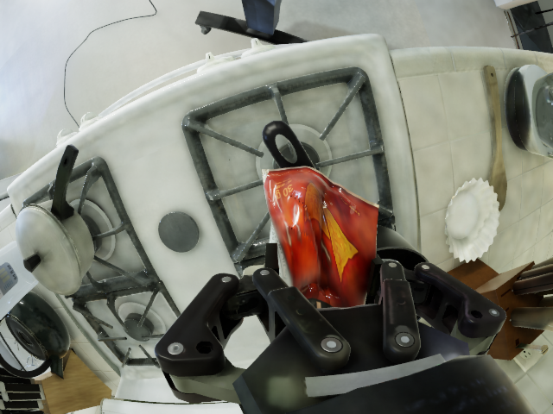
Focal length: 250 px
> Judging from the image, how far is the silver lidded cookware at (34, 237) from the stove grate at (239, 252)?
32.3 centimeters.
> Judging from the image, how far is the white fluted container at (467, 226) from the black pot at (301, 161)?
39.0 centimeters.
> Judging from the image, how far is the knife at (529, 320) from the spot at (479, 145)?
29.9 centimeters.
> Judging from the image, how far is the spot at (357, 5) from the spot at (36, 306)?
174.4 centimeters.
